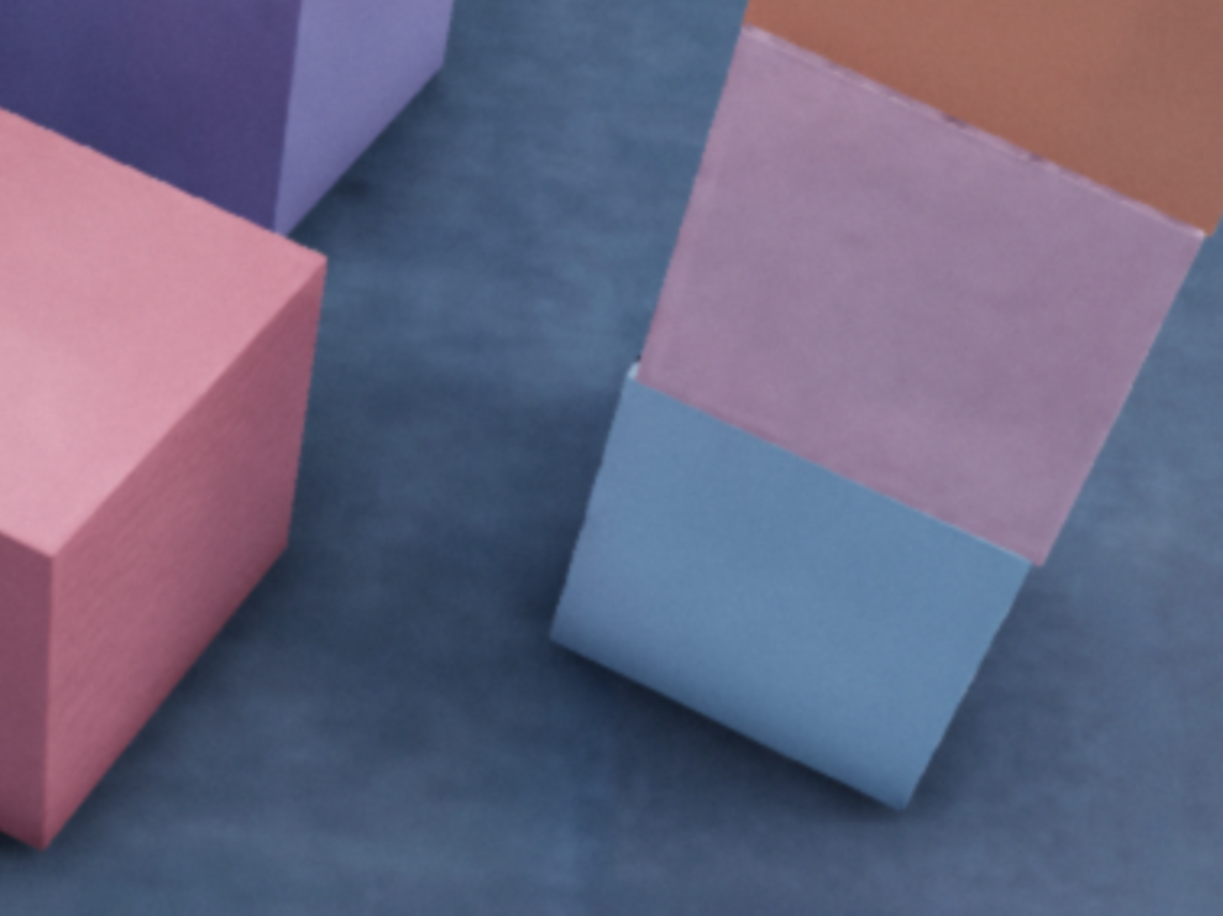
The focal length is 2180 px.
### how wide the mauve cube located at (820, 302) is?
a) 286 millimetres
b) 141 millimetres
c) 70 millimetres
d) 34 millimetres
c)

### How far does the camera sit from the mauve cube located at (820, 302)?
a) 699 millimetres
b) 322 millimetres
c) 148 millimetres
b)

